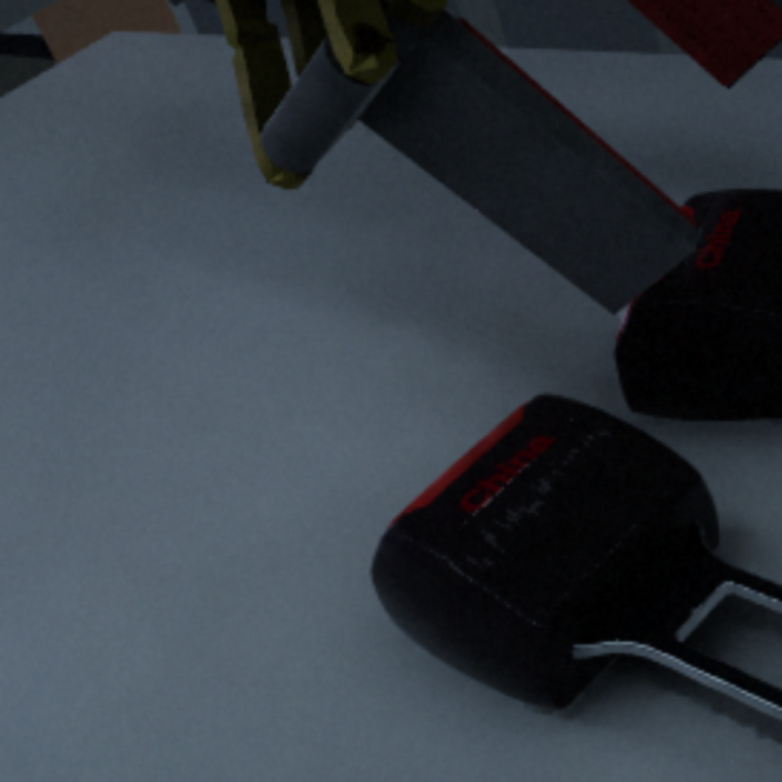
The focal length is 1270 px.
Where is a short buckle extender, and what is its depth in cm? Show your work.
Position in the image: (545, 582)
Edge pixels: (542, 707), (714, 501)
Size in pixels = sqrt((714 - 542)**2 + (707 - 501)**2) = 268 px
Real size ~ 4.8 cm
Depth = focal length * real size / size in pixels = 1270 * 4.8 / 268 = 22.7 cm
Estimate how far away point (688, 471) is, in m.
0.222
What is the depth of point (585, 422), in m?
0.233
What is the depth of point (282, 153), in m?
0.210
